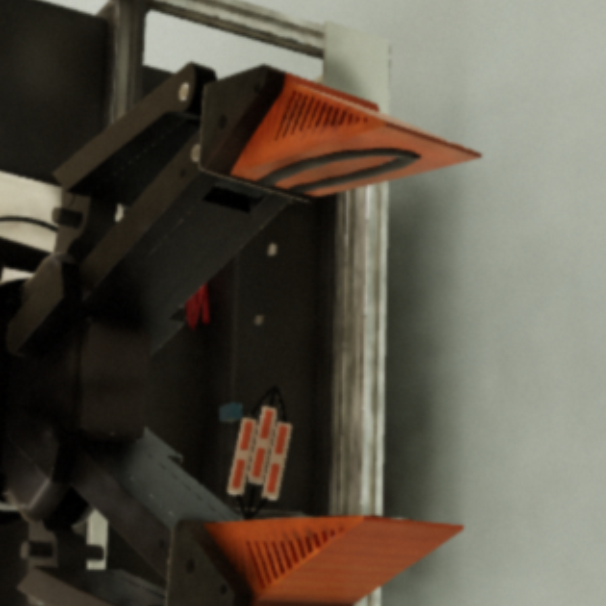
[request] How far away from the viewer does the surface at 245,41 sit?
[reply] 161.4 centimetres from the camera.
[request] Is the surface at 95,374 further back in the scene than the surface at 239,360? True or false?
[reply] false
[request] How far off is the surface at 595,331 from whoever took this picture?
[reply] Roughly 96.1 centimetres from the viewpoint.
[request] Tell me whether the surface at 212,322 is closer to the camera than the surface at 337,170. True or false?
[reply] false
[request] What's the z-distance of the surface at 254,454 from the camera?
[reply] Roughly 51.2 centimetres from the viewpoint.
